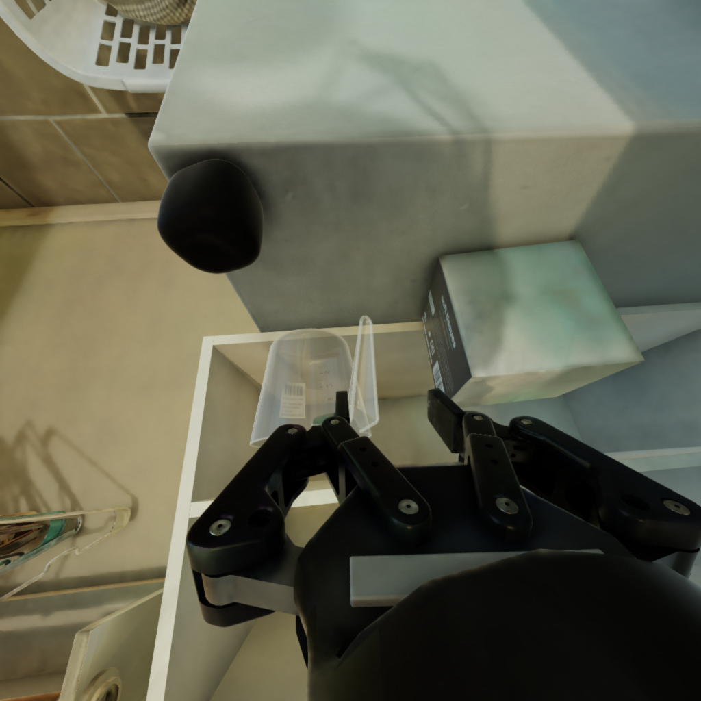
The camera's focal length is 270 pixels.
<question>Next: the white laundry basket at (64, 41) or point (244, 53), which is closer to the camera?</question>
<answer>point (244, 53)</answer>
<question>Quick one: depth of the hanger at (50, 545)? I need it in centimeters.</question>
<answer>about 53.1 centimeters</answer>
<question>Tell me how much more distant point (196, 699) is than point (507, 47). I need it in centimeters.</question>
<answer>about 5.2 centimeters</answer>
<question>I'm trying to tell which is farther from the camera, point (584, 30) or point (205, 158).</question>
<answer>point (584, 30)</answer>
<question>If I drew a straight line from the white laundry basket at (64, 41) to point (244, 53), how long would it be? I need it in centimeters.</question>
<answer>about 67.1 centimeters</answer>
